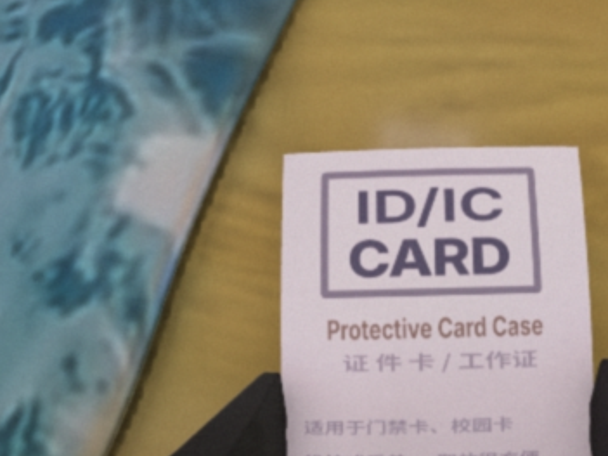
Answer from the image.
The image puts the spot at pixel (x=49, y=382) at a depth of 13.9 cm.
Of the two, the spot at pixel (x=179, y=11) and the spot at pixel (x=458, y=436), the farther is the spot at pixel (x=179, y=11).
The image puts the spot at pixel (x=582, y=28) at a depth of 15.9 cm.
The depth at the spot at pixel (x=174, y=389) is 14.5 cm.
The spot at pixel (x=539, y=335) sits 10.2 cm from the camera.
